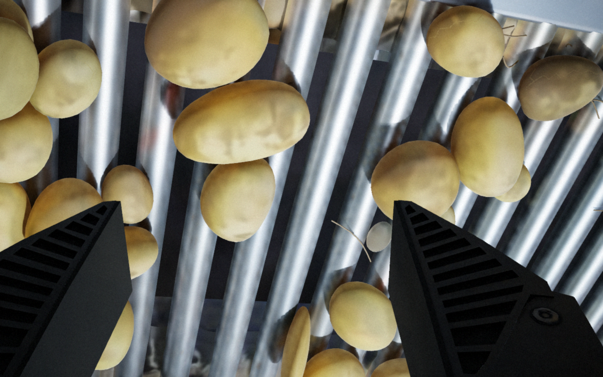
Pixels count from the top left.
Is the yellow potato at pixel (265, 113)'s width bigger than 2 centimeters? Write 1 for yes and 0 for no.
1
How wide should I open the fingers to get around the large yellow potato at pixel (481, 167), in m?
That'd be about 0.039 meters.
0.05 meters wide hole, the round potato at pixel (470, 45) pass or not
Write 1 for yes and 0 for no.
1
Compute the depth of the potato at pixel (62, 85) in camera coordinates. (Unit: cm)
It's 27.9 centimeters away.
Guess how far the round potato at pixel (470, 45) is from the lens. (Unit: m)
The camera is 0.305 meters from the round potato at pixel (470, 45).
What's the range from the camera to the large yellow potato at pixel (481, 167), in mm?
About 337 millimeters.
